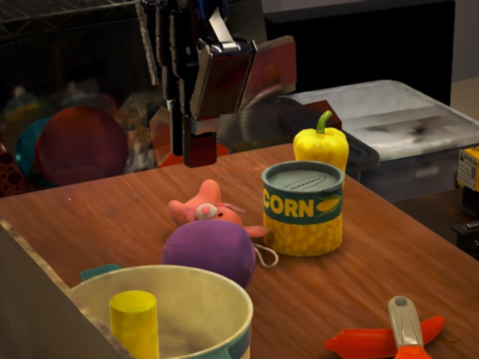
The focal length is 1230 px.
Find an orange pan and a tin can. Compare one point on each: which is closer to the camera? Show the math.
Orange pan: at (409, 319), depth ~ 81.1 cm
Tin can: at (318, 215), depth ~ 95.6 cm
Compare the depths: 81.1 < 95.6
Closer: orange pan
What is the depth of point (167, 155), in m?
2.347
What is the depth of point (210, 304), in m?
0.820
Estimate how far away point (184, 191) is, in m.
1.094
